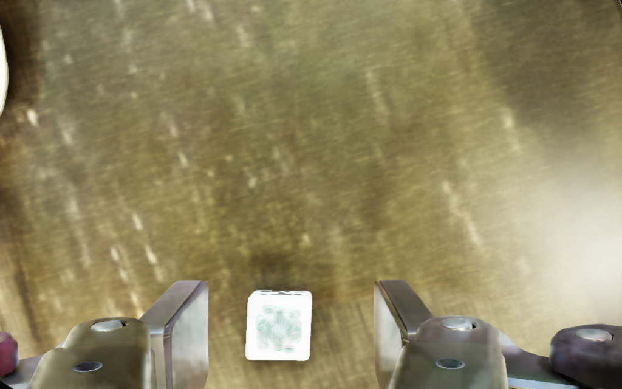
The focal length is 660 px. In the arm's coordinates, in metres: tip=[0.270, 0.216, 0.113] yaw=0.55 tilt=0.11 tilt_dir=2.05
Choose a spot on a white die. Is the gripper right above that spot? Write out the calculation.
White die: at (270, 335)
Going straight down, the gripper lands at: (293, 311)
Gap right in the image ≈ -0.006 m
Gap up in the image ≈ -0.006 m
Image right, in the arm's axes = (cos(yaw), sin(yaw)) = (cos(0.55), sin(0.55)) = (0.853, 0.523)
Image up, in the arm's axes = (-sin(yaw), cos(yaw)) = (-0.523, 0.853)
Move = gap right * image right + gap up * image up = -0.006 * (0.853, 0.523) + (-0.006) * (-0.523, 0.853) = (-0.002, -0.008) m
Goal = tip + move = (0.270, 0.216) + (-0.002, -0.008) = (0.268, 0.208) m
Distance to move = sqrt((-0.002)^2 + (-0.008)^2) = 0.008 m
Lined up (within 0.02 m)? 0.008 < 0.02, so yes
